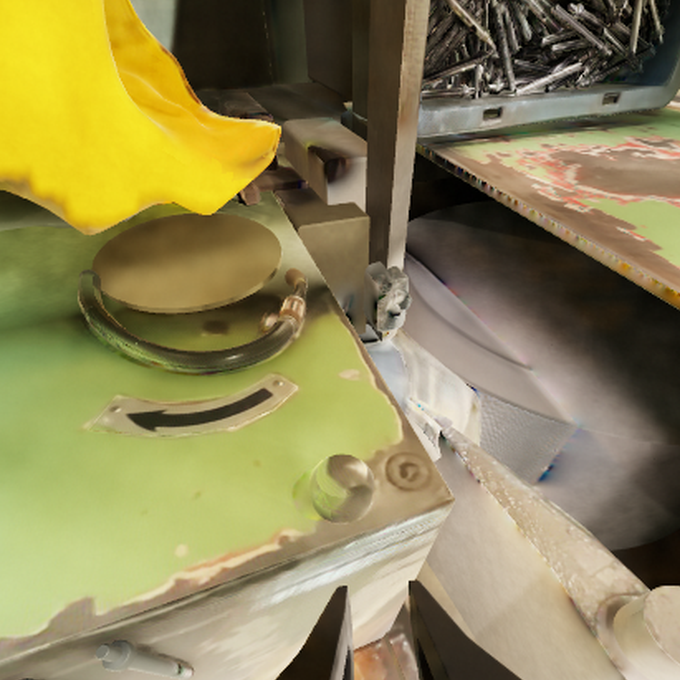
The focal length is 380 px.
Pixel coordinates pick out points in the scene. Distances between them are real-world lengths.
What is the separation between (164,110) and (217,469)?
0.174 meters

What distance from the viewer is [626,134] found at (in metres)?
0.429

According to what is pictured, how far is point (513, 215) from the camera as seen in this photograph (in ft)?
1.717

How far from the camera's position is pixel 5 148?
17.4cm

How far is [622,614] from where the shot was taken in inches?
5.71

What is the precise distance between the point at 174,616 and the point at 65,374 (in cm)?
11.6

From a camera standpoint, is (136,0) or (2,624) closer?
(2,624)

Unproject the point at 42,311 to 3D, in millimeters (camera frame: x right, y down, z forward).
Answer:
(-146, -4, 208)

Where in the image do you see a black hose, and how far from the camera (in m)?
(134, 349), 0.172 m

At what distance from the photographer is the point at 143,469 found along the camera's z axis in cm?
13.4

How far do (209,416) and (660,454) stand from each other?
0.939 feet

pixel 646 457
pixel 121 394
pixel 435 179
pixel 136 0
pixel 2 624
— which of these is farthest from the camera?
pixel 435 179

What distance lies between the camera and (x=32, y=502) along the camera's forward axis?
0.405 feet

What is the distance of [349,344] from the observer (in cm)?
18.8

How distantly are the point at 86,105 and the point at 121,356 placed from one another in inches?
3.70

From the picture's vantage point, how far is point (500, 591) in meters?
0.219

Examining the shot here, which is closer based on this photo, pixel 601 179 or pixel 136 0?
pixel 601 179

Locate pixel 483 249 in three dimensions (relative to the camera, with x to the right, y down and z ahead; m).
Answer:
(0.158, -0.078, 0.450)
